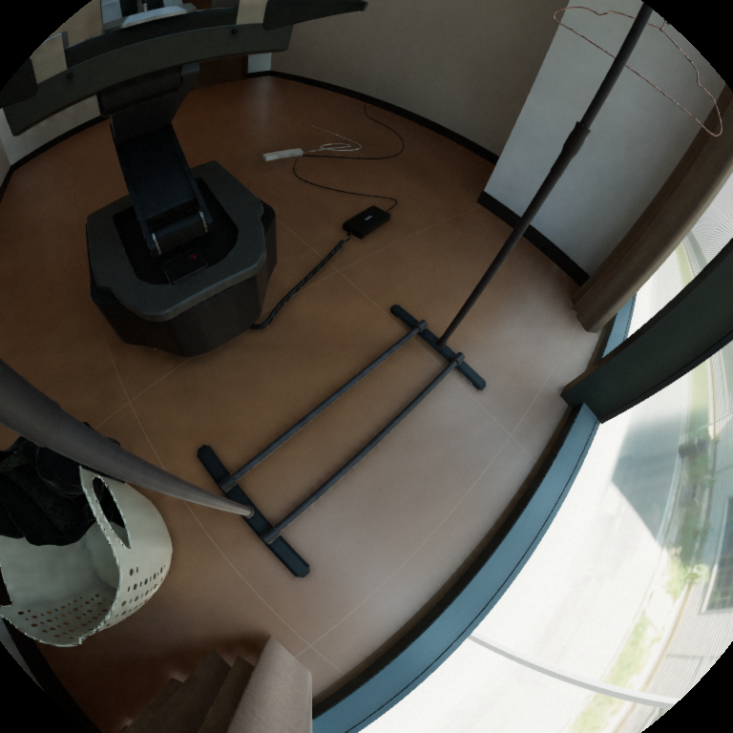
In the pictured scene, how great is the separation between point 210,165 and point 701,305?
1.471 meters

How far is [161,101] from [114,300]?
0.438 meters

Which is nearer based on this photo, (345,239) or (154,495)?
(154,495)

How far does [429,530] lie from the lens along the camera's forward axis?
0.682 metres

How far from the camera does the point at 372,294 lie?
1006mm

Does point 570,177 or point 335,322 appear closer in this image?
point 335,322

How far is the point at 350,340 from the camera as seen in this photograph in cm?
90.4

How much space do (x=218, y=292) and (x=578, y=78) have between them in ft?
5.230

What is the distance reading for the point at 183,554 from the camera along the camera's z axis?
547mm

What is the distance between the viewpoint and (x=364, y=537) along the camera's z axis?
65.1cm

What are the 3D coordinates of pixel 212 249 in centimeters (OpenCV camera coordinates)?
(-36.7, -27.8, 65.5)

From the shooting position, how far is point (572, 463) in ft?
2.504

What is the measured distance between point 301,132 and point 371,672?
2534mm

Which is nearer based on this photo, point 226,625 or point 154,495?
point 226,625

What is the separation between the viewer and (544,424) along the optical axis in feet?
2.901

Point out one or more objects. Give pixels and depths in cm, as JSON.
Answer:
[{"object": "clothes rack", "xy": [62, 432], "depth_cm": 9.5}, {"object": "charger", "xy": [368, 224], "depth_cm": 114.3}, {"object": "white laundry basket", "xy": [97, 558], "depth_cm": 46.9}]

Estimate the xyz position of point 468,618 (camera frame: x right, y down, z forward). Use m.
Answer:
(0.230, 0.570, 0.527)

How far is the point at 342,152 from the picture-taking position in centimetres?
153.6
